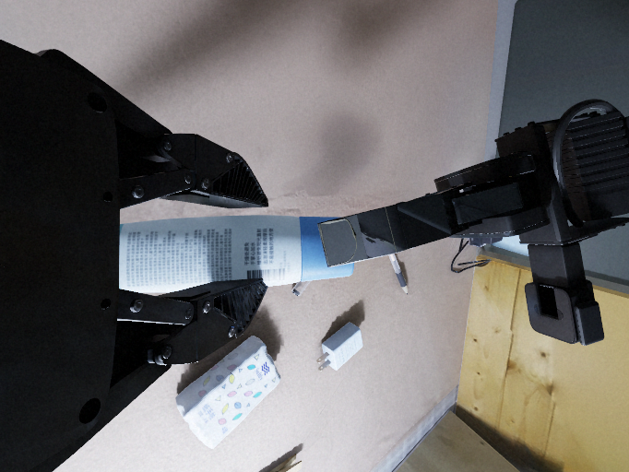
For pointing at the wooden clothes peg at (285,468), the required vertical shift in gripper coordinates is down.
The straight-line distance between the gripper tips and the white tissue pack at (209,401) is 0.160 metres.
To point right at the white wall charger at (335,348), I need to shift 0.016 metres to the right and 0.127 metres down.
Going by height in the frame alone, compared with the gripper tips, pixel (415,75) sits higher.
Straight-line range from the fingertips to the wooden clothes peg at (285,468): 0.324 metres.
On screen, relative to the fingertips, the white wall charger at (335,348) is lower.
